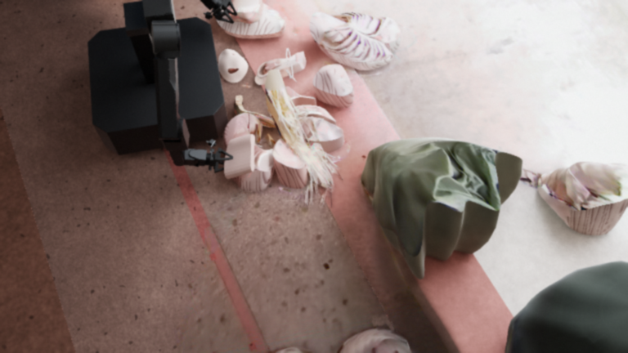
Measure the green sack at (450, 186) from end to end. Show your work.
Actual size ≈ 63.4 cm
Opposite edges: (379, 223), (513, 155)
Size in the image = √((513 − 379)² + (223 − 155)²) = 150 px
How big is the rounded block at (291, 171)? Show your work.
Actual size ≈ 21.3 cm
Opposite edges: (286, 144), (294, 188)
Size in the image = √((294 − 286)² + (188 − 144)²) = 45 px
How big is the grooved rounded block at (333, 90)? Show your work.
Actual size ≈ 23.0 cm
Opposite edges: (324, 66), (340, 107)
Size in the image = √((340 − 324)² + (107 − 66)²) = 44 px
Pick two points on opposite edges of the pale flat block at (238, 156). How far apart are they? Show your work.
Actual size ≈ 18.6 cm
Opposite edges: (238, 175), (240, 136)
Size in the image = √((240 − 238)² + (175 − 136)²) = 39 px
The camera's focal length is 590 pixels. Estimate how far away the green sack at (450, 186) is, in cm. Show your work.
Distance from the camera = focal length × actual size ÷ size in the image = 590 × 63.4 ÷ 150 = 249.4 cm
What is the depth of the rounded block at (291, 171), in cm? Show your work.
Distance from the camera = focal length × actual size ÷ size in the image = 590 × 21.3 ÷ 45 = 279.3 cm
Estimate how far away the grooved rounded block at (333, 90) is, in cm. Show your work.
Distance from the camera = focal length × actual size ÷ size in the image = 590 × 23.0 ÷ 44 = 308.4 cm
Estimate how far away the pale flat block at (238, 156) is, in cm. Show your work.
Distance from the camera = focal length × actual size ÷ size in the image = 590 × 18.6 ÷ 39 = 281.4 cm
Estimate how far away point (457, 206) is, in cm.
228.0
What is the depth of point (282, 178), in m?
2.836
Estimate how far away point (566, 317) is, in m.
1.953
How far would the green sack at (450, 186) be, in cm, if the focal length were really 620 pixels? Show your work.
Distance from the camera = focal length × actual size ÷ size in the image = 620 × 63.4 ÷ 150 = 262.1 cm
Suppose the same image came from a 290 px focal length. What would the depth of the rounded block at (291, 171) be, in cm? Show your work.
Distance from the camera = focal length × actual size ÷ size in the image = 290 × 21.3 ÷ 45 = 137.3 cm
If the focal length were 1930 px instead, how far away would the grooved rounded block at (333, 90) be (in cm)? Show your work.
Distance from the camera = focal length × actual size ÷ size in the image = 1930 × 23.0 ÷ 44 = 1008.9 cm
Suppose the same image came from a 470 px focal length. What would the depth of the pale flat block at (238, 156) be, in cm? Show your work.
Distance from the camera = focal length × actual size ÷ size in the image = 470 × 18.6 ÷ 39 = 224.2 cm
